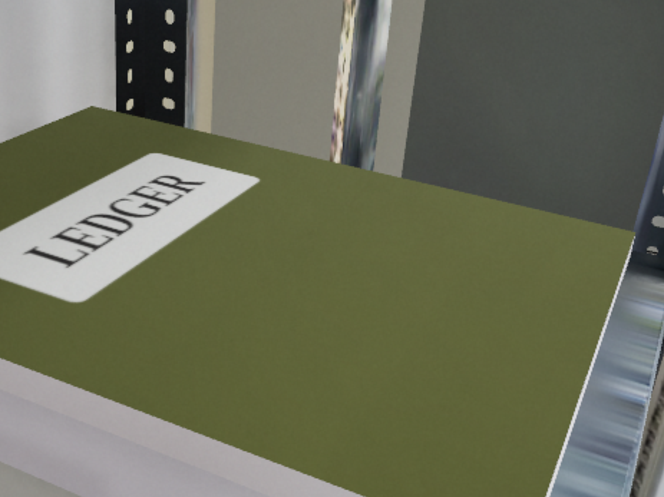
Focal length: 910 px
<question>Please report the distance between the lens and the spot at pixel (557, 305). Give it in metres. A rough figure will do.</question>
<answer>0.31 m</answer>
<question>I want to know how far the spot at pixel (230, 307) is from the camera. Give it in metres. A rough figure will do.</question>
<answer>0.29 m</answer>
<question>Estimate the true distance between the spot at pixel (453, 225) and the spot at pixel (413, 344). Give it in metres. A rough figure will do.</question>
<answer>0.09 m</answer>
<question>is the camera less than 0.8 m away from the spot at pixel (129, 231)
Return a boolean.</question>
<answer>true</answer>
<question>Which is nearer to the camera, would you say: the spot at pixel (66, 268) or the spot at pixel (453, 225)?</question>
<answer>the spot at pixel (66, 268)</answer>
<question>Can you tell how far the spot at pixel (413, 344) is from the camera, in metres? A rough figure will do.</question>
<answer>0.28 m</answer>
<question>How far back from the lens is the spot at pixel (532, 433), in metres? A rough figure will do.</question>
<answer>0.25 m</answer>
